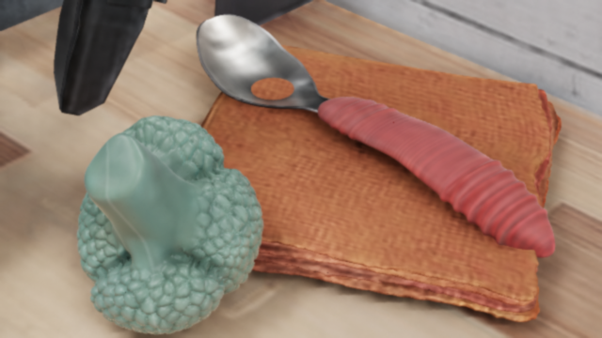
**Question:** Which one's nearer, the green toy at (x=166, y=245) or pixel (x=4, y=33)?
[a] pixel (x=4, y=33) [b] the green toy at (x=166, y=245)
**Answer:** [b]

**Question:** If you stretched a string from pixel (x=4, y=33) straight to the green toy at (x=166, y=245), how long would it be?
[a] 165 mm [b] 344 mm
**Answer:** [a]

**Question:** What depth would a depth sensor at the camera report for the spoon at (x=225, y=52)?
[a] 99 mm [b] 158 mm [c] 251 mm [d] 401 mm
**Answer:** [d]

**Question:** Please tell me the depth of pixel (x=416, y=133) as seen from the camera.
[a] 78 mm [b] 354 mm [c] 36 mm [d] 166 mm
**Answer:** [b]

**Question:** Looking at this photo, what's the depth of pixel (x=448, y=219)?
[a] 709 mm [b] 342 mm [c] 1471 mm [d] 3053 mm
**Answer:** [b]

